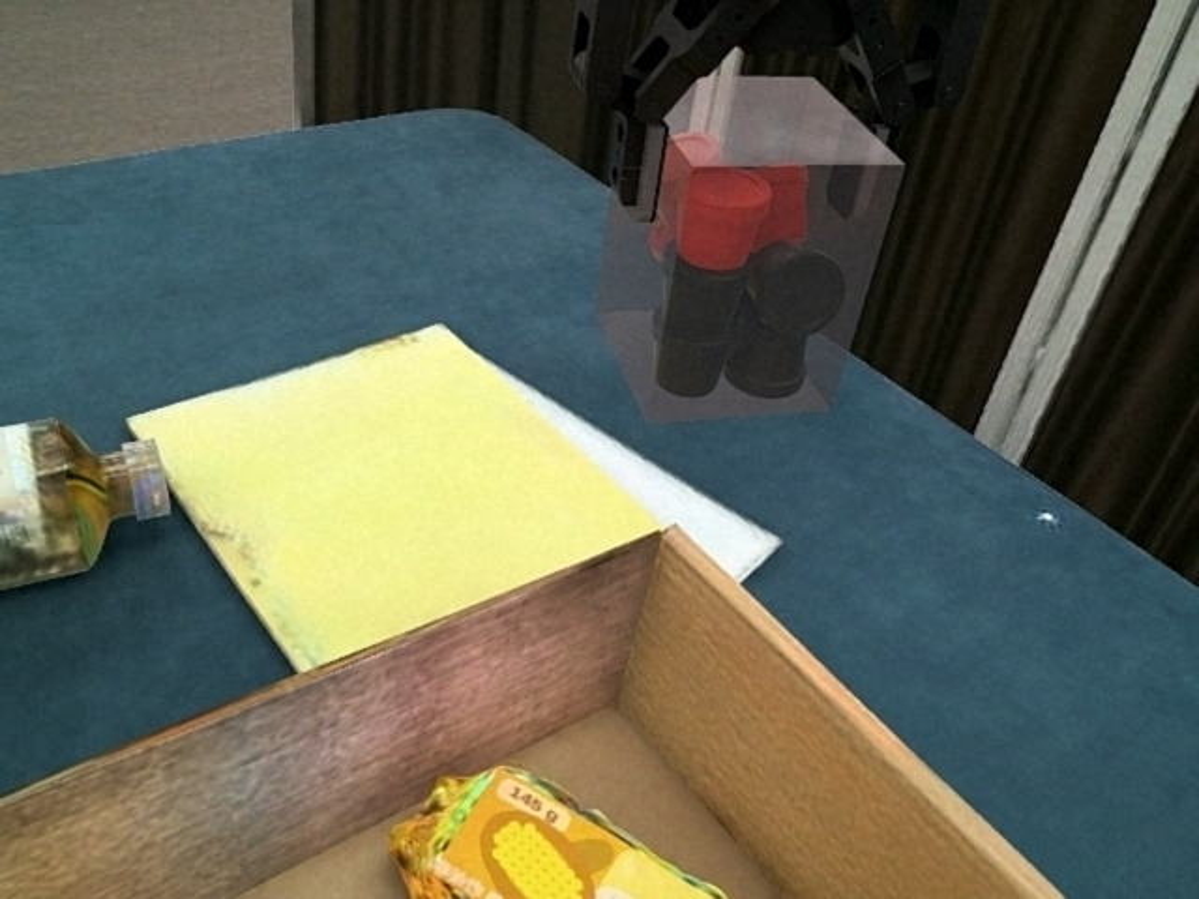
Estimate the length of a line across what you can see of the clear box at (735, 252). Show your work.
Real span ≈ 13.9 cm
Edges: (684, 421), (789, 76)
Span in the image = √((789 - 684)² + (421 - 76)²) = 361 px
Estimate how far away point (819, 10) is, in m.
0.36
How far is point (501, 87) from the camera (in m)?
1.29
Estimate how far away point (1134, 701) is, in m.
0.57
